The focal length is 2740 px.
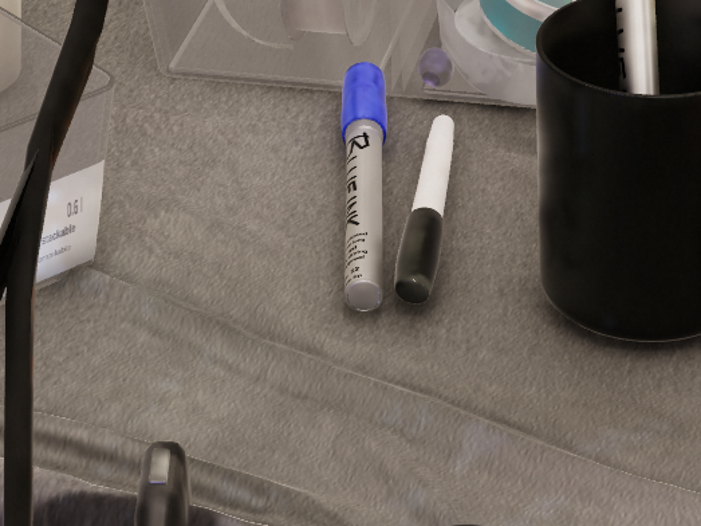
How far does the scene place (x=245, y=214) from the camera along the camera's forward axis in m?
1.060

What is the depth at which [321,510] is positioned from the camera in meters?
0.894

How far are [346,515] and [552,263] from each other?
14.0 cm

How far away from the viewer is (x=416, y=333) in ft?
3.251

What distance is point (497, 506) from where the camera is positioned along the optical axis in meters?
0.901

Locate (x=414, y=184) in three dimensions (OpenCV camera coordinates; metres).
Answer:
(0.025, -0.031, 1.078)

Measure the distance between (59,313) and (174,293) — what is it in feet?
0.143

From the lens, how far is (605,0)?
3.226ft

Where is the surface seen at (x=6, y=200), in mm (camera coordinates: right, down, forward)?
(-123, -22, 977)

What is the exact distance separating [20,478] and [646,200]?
0.474m

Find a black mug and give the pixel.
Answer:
(631, 161)

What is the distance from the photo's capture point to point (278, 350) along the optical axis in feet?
3.192

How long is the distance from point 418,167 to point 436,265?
93 millimetres

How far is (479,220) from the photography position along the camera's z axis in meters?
1.055

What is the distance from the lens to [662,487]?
0.894 meters
